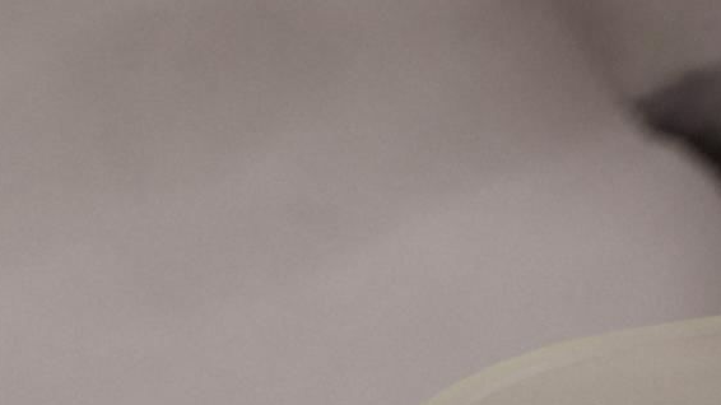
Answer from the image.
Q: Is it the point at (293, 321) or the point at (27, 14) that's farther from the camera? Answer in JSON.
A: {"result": "point at (293, 321)"}
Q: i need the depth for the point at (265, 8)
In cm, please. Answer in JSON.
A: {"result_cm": 25}
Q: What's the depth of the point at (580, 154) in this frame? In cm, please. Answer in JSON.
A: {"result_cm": 27}
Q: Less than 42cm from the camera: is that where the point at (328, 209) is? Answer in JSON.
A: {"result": true}
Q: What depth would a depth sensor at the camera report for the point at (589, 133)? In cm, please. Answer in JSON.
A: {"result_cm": 27}
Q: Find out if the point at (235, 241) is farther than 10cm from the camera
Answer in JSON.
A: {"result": true}
